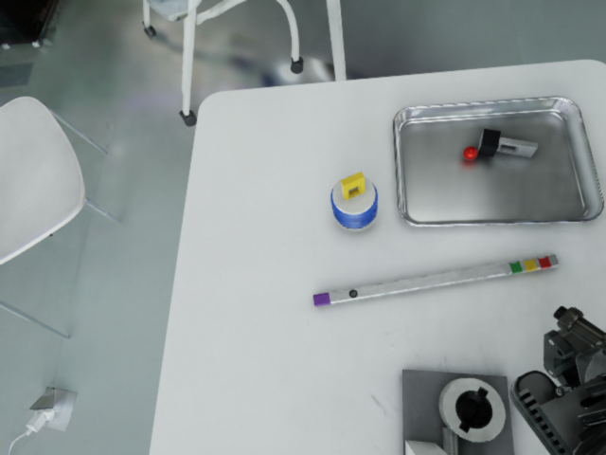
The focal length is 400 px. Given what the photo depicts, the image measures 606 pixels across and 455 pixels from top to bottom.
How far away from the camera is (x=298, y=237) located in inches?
21.03

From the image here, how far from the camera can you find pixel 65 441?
1.217m

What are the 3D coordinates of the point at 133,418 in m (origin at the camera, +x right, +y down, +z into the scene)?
(-0.507, 0.572, 1.210)

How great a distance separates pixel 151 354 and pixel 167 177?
63.2 centimetres

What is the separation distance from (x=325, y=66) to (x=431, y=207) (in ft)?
4.002

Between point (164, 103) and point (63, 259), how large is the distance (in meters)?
0.708

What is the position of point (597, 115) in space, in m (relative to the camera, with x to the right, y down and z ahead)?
(0.388, -0.148, 0.530)

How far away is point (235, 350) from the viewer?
494 millimetres

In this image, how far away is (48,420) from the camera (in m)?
1.232

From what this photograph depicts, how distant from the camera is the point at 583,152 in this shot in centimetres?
49.9

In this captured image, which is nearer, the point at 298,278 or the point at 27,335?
the point at 298,278

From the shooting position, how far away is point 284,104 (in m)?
0.616

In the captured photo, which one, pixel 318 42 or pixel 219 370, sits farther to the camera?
pixel 318 42

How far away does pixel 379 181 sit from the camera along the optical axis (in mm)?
545

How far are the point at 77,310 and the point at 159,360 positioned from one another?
0.360m

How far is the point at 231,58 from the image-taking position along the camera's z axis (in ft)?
5.480

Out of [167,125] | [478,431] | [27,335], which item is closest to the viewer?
[478,431]
